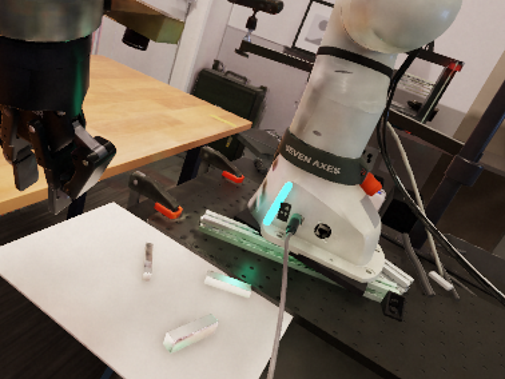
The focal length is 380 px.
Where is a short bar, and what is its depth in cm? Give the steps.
Pixel: (187, 336)
Edges: (164, 344), (217, 320)
Span in pixels = √((217 - 164)² + (344 - 320)²) = 58 px
True span ≈ 6.1 cm
Depth = focal length × true span / span in pixels = 380 × 6.1 / 58 = 40.0 cm
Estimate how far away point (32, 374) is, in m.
1.03
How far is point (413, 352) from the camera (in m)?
0.47
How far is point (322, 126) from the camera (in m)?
0.51
